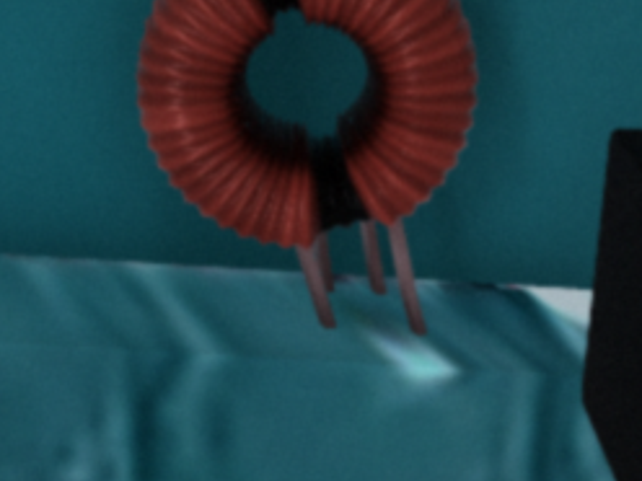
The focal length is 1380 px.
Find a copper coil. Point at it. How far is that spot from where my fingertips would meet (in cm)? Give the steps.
Where the fingertips would meet: pixel (263, 257), depth ≈ 8.7 cm
Copper coil: pixel (182, 84), depth ≈ 10.6 cm
Ahead = object depth - fingertip depth = 10.6 - 8.7 = 1.9 cm
Right of the fingertips ≈ -0.7 cm
Down from the fingertips ≈ -1.1 cm
Distance = sqrt(ahead^2 + right^2 + down^2) = sqrt(1.9^2 + (-0.7)^2 + (-1.1)^2) = 2.3 cm
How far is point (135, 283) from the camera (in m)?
0.120
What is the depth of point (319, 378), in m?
0.112
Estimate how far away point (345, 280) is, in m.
0.123
